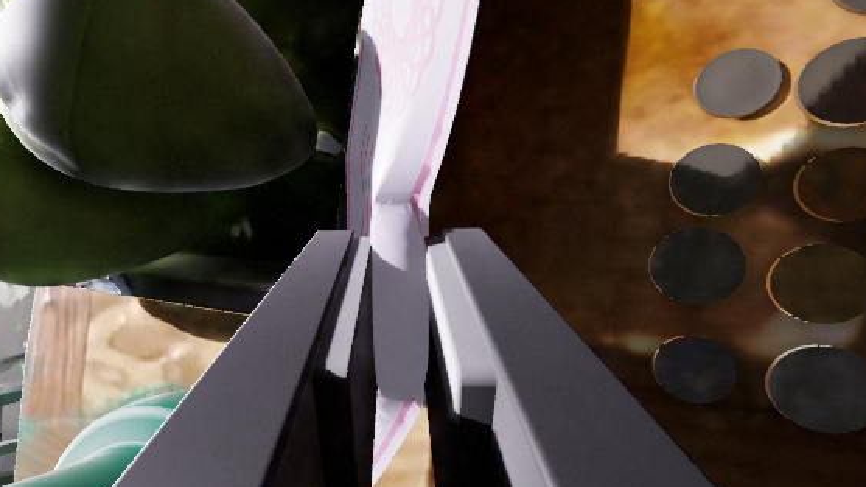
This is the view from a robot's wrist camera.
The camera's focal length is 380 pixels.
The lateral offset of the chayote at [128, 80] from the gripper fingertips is 0.061 m left.
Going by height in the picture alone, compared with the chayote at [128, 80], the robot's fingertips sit lower.
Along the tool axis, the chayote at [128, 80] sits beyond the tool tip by 0.032 m.
